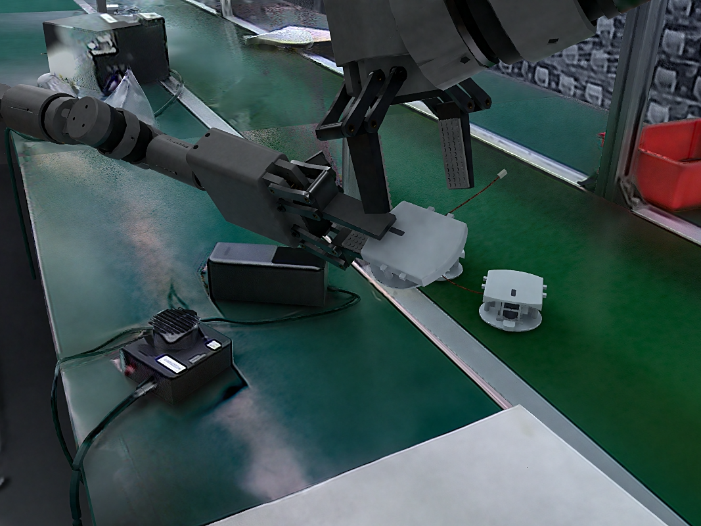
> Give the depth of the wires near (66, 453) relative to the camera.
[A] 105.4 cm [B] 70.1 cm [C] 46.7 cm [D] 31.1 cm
B
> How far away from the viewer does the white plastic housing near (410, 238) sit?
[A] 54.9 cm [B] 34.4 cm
A
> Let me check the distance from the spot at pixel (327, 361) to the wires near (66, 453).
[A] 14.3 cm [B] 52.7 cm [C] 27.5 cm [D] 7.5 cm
C
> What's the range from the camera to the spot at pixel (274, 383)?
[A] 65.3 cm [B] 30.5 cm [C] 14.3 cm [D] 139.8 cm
A
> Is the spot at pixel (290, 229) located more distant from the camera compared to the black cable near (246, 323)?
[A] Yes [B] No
B
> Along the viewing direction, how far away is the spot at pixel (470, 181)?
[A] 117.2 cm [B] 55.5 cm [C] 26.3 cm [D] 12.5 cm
B
